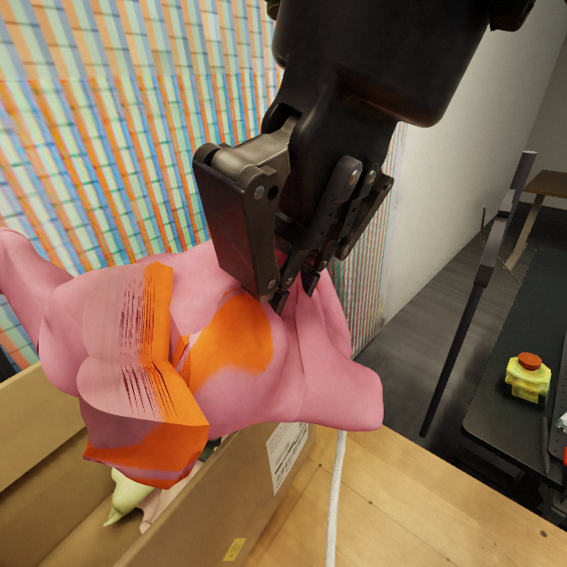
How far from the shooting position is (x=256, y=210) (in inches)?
3.97

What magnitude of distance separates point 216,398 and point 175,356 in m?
0.03

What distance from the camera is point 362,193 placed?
0.15 meters

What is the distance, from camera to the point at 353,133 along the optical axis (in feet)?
0.41

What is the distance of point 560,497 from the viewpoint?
1.759 ft

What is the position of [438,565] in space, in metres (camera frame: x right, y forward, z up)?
(0.227, 0.423, -0.413)

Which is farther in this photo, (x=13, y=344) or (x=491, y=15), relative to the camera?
(x=13, y=344)

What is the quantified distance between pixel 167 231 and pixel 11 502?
19.61 inches

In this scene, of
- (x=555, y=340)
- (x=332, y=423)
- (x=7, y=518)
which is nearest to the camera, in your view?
(x=332, y=423)

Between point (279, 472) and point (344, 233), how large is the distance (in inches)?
15.43

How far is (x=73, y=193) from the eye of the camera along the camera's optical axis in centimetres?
55.7

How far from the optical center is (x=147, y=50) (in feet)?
1.86

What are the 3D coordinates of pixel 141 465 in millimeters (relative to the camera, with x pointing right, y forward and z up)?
(-44, 99, -57)

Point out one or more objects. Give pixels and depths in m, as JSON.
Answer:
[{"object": "pink cloth", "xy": [156, 381], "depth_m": 0.112}, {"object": "emergency stop button", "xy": [533, 376], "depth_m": 0.658}, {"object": "white rope", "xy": [333, 523], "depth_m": 0.410}]

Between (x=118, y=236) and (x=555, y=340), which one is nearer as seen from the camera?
(x=118, y=236)

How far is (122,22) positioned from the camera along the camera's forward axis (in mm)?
530

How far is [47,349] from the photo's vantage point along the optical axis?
14.8 cm

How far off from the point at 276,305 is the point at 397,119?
107mm
